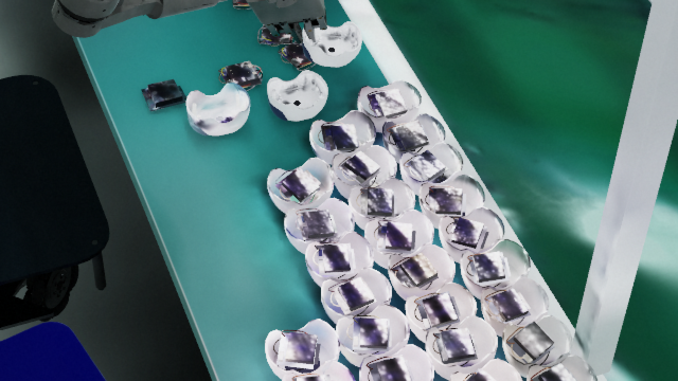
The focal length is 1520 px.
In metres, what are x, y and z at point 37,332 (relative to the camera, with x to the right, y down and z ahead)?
(-0.458, 0.216, 2.315)

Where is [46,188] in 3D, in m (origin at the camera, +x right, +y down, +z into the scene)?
(-0.545, -0.003, 2.835)

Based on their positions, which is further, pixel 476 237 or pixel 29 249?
pixel 29 249

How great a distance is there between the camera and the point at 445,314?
194.6 cm

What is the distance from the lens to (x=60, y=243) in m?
2.74

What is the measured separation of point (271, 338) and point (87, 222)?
0.94m

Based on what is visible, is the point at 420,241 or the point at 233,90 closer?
the point at 420,241

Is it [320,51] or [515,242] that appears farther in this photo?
[320,51]

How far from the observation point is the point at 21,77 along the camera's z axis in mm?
3049

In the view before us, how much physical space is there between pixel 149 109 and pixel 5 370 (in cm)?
44.4

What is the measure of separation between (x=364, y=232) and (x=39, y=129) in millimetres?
1106

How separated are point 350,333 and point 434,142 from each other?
377 millimetres

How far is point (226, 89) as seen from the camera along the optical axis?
7.376ft

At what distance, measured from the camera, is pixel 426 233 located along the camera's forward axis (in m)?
2.07

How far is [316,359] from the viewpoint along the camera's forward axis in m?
1.90

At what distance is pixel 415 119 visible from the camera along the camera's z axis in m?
2.21

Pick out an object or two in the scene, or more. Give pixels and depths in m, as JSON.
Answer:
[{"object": "electronic component", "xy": [491, 271], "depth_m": 1.998}]

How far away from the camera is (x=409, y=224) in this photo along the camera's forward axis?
6.724 ft
